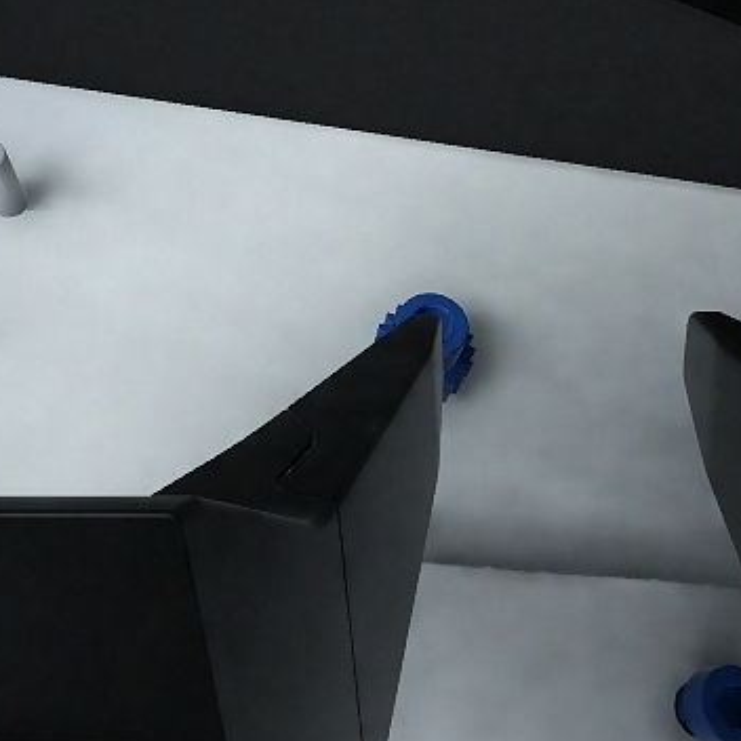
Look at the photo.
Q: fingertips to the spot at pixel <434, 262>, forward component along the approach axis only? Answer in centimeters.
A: Approximately 8.7 centimeters
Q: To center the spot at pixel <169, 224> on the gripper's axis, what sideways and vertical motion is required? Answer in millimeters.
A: 86 millimeters to the left, then 12 millimeters down
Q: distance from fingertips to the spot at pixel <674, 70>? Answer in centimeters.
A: Approximately 18.0 centimeters
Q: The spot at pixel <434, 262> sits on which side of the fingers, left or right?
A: Left
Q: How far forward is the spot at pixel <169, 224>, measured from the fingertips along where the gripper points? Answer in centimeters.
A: Approximately 8.0 centimeters
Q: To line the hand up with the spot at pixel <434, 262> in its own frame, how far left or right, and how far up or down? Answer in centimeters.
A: 2.3 centimeters to the left, then 2.4 centimeters down
